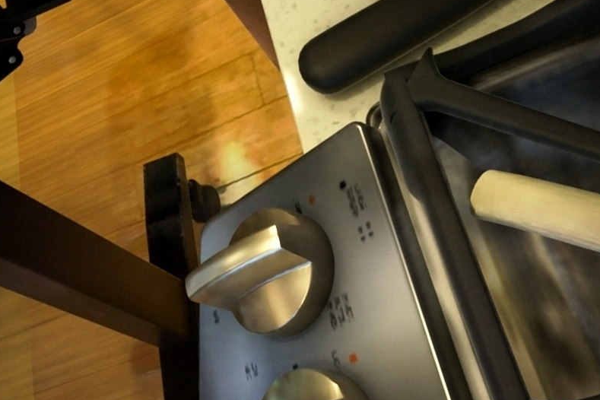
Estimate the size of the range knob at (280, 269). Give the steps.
Actual span ≈ 5.3 cm
Edge pixels: (234, 315), (323, 228)
Span in the image = √((323 − 234)² + (315 − 228)²) = 124 px
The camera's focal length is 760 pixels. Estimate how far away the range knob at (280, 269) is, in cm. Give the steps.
Depth = focal length × actual span ÷ span in the image = 760 × 5.3 ÷ 124 = 32.5 cm
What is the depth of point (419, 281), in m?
0.279
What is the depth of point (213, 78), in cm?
159.4
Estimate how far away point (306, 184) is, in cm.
32.5
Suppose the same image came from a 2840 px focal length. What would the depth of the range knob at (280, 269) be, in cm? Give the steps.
Depth = focal length × actual span ÷ span in the image = 2840 × 5.3 ÷ 124 = 121.4 cm
